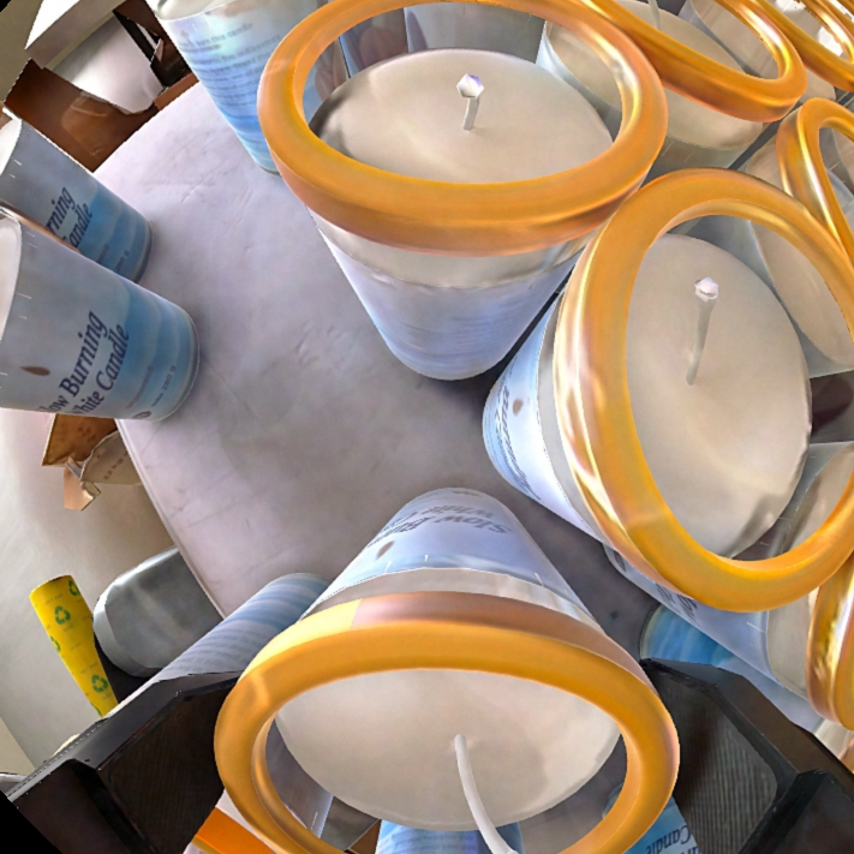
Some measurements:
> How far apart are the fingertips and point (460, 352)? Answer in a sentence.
The gap between the jaw tips and point (460, 352) is about 9.1 cm.
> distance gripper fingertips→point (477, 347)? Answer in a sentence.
The distance from the fingertips to point (477, 347) is 9.0 cm.
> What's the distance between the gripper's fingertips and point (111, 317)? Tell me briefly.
Straight-line range from the fingertips to point (111, 317): 16.8 cm.
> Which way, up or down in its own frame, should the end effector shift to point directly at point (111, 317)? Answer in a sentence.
In the gripper's frame, the vertical direction toward point (111, 317) is up.
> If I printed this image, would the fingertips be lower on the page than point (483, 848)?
No.
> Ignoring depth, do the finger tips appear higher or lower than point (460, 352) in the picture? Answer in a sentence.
In the picture, the finger tips appear lower than point (460, 352).
